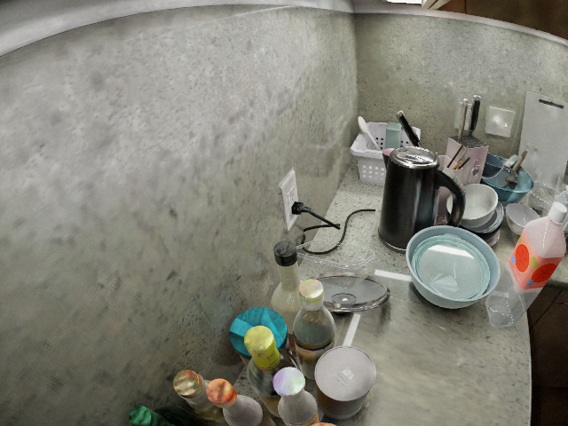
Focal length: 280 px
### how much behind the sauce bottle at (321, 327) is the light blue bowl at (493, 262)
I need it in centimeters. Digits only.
14.5

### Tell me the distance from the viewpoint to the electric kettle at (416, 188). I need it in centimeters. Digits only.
58.6

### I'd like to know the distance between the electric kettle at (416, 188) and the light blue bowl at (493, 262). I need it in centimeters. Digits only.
25.0

